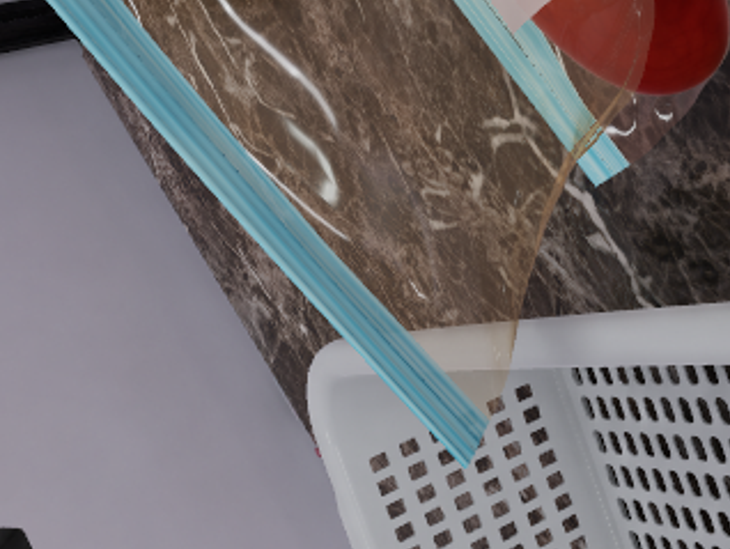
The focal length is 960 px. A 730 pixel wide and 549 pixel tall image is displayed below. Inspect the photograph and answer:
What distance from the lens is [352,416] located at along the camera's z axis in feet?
1.30

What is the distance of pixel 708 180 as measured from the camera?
1.047ft

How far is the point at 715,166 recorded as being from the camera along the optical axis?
1.032ft

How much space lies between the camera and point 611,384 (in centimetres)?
39.2

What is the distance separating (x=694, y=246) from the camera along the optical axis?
33.5cm

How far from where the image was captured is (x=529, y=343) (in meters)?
0.26

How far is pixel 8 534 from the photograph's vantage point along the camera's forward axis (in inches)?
4.07

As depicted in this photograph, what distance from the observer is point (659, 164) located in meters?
0.34

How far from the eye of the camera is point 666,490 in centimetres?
38.5
